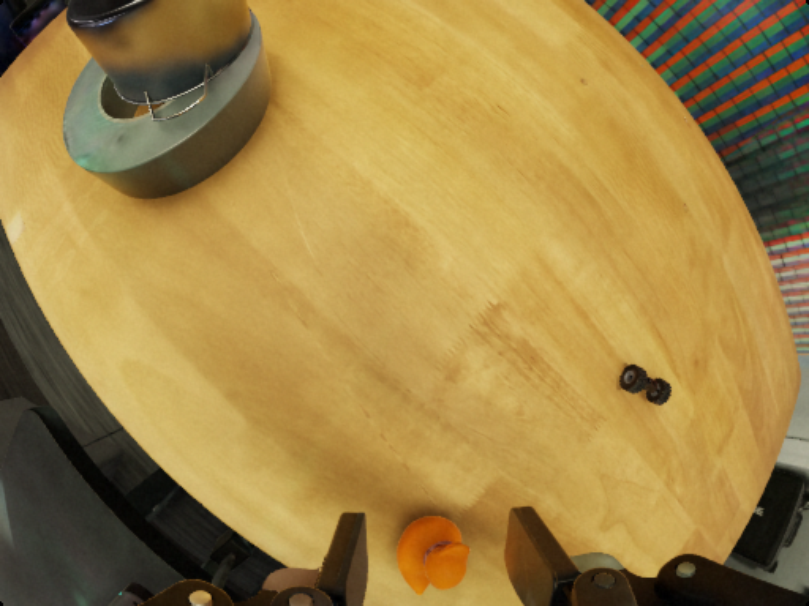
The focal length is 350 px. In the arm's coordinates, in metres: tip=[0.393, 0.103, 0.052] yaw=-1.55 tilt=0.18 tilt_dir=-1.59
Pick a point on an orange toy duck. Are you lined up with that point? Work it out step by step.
Orange toy duck: at (427, 545)
Spot straight below the gripper: (389, 437)
Offset right in the image ≈ 0.018 m
Offset up in the image ≈ -0.062 m
Image right, in the arm's axes = (cos(yaw), sin(yaw)) = (cos(-1.55), sin(-1.55)) = (0.021, -1.000)
Image up, in the arm's axes = (-sin(yaw), cos(yaw)) = (1.000, 0.021)
Move = offset right * image right + offset up * image up = 0.018 * (0.021, -1.000) + (-0.062) * (1.000, 0.021) = (-0.062, -0.019) m
Target = tip + move = (0.393, 0.103) + (-0.062, -0.019) = (0.331, 0.084) m
Distance to move = sqrt((-0.062)^2 + (-0.019)^2) = 0.065 m
Lined up (within 0.02 m)? 0.065 >= 0.02, so no
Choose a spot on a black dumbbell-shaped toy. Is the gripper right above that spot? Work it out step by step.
Black dumbbell-shaped toy: at (634, 384)
Spot straight below the gripper: (389, 437)
Offset right in the image ≈ 0.173 m
Offset up in the image ≈ 0.020 m
Image right, in the arm's axes = (cos(yaw), sin(yaw)) = (cos(-1.55), sin(-1.55)) = (0.021, -1.000)
Image up, in the arm's axes = (-sin(yaw), cos(yaw)) = (1.000, 0.021)
Move = offset right * image right + offset up * image up = 0.173 * (0.021, -1.000) + 0.020 * (1.000, 0.021) = (0.024, -0.173) m
Target = tip + move = (0.393, 0.103) + (0.024, -0.173) = (0.417, -0.070) m
Distance to move = sqrt(0.024^2 + (-0.173)^2) = 0.175 m
Lined up (within 0.02 m)? 0.175 >= 0.02, so no
